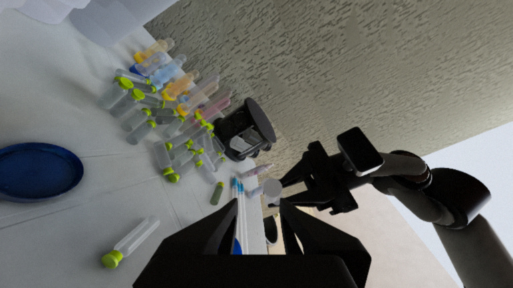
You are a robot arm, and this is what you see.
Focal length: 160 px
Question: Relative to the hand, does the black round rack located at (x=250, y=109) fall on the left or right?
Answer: left

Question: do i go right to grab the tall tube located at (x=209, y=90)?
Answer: no

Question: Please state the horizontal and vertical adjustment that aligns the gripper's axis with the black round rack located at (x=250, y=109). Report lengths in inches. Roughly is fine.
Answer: 1 inch left, 2 inches up

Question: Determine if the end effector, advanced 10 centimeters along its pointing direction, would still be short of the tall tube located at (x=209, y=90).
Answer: yes

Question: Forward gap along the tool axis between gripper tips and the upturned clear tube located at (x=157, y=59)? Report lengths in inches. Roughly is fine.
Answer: around 10 inches

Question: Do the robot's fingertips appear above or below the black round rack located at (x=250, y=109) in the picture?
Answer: below

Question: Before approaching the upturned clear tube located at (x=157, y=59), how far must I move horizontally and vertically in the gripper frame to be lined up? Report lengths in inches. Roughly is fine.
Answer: 8 inches left and 7 inches up

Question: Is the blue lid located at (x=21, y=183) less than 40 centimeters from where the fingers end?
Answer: yes

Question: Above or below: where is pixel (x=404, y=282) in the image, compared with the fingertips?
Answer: below

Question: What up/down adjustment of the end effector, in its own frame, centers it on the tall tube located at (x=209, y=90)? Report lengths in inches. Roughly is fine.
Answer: 4 inches up

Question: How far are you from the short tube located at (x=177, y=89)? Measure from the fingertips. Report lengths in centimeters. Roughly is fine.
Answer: around 36 centimeters

